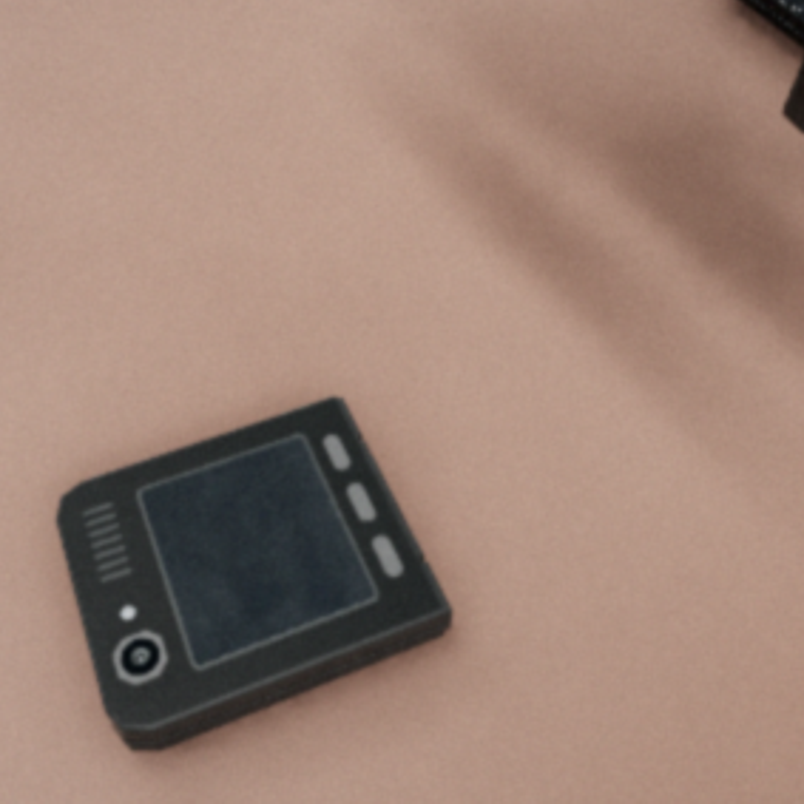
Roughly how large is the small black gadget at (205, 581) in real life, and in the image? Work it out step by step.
Actual size ~ 8.3 cm
Edges: (85, 630), (397, 505)
Size in the image = sqrt((397 - 85)**2 + (630 - 505)**2) = 336 px
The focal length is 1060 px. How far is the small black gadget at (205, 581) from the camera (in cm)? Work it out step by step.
Depth = focal length * actual size / size in the image = 1060 * 8.3 / 336 = 26.2 cm
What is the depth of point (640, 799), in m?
0.242
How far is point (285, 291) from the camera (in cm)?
35.3
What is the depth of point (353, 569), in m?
0.265
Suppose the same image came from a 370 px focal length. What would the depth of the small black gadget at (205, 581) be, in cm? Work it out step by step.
Depth = focal length * actual size / size in the image = 370 * 8.3 / 336 = 9.1 cm
